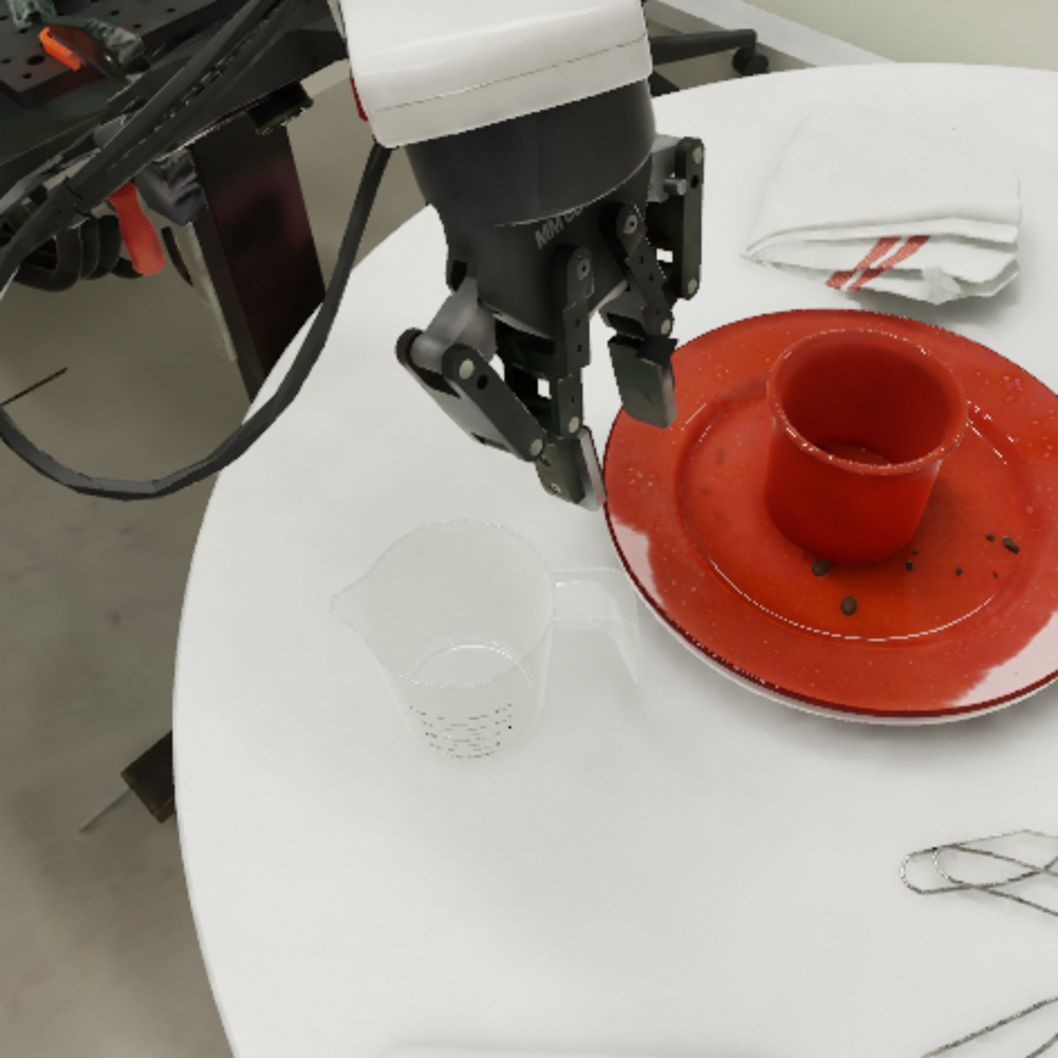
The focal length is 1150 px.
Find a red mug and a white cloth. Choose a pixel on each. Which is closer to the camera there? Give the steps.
Red mug: at (888, 395), depth: about 58.2 cm
White cloth: at (861, 205), depth: about 73.1 cm
Comparison: 58.2 < 73.1
Closer: red mug
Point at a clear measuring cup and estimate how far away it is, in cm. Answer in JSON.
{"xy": [471, 669], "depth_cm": 55.0}
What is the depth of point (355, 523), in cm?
61.3
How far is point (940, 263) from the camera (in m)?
0.690
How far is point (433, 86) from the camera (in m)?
0.242
